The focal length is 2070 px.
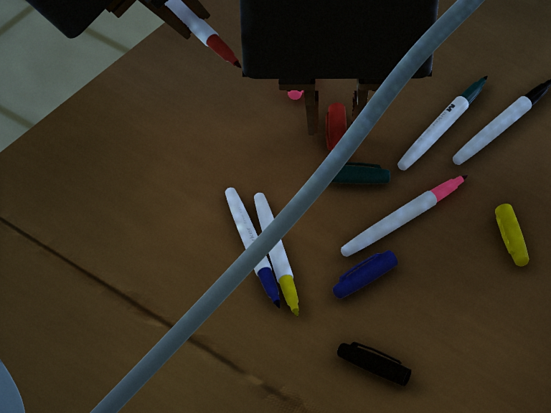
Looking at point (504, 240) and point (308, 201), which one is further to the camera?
point (504, 240)

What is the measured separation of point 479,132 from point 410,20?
0.474 ft

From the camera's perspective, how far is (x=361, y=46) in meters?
1.499

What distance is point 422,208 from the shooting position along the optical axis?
5.040 ft

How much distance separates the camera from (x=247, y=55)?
59.41 inches

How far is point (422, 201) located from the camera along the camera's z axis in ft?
5.041

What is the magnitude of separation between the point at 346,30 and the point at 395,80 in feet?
2.047

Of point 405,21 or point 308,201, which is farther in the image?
point 405,21

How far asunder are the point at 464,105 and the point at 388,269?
0.180 metres

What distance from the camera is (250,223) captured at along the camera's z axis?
1.524m

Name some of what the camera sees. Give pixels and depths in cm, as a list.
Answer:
- long thin grey cylinder (214, 292): 86.4 cm
- blue cap (345, 286): 148.0 cm
- black cap (364, 357): 143.3 cm
- green marker (413, 156): 157.2 cm
- yellow marker (291, 299): 147.4 cm

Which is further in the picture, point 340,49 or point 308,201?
point 340,49

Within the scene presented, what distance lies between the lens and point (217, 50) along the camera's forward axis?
1.475 meters

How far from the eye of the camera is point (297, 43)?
1.497 m

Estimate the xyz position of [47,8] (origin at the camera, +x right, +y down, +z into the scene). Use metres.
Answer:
(-0.157, -0.137, 1.424)

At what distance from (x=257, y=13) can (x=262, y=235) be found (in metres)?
0.618

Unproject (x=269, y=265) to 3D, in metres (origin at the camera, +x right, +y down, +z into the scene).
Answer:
(-0.004, 0.043, 1.495)

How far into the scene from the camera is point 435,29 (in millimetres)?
852
